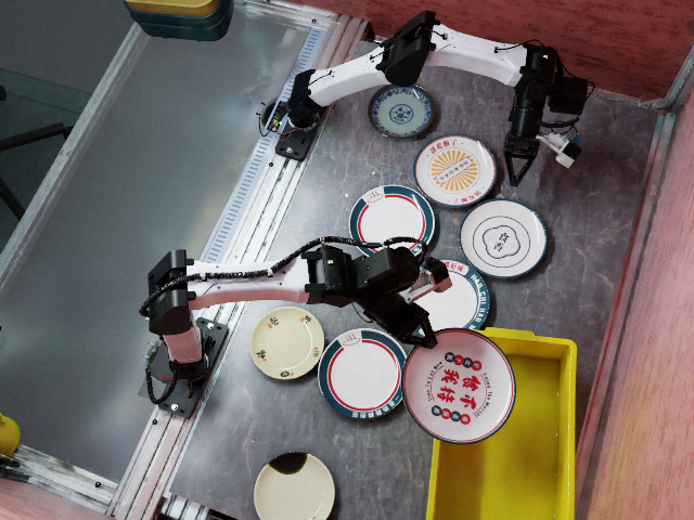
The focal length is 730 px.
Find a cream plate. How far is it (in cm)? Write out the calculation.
Location: (308, 480)
Opposite edges: (255, 485), (333, 485)
Apparent span = 333 - 255 = 78 px
True span ~ 14.8 cm
Depth = focal length * true span / apparent span = 730 * 14.8 / 78 = 138.5 cm
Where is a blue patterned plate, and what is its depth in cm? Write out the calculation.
Location: (415, 108)
Opposite edges: (367, 112), (434, 112)
Apparent span = 434 - 367 = 67 px
True span ~ 15.1 cm
Depth = focal length * true span / apparent span = 730 * 15.1 / 67 = 164.5 cm
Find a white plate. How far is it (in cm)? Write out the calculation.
Location: (468, 401)
Opposite edges: (413, 419), (504, 354)
Apparent span = sqrt((504 - 413)**2 + (419 - 354)**2) = 112 px
True span ~ 19.5 cm
Depth = focal length * true span / apparent span = 730 * 19.5 / 112 = 127.1 cm
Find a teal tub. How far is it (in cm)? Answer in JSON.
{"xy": [197, 35], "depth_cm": 174.7}
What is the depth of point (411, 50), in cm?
130.4
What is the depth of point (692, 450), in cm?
77.8
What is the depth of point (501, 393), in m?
1.237
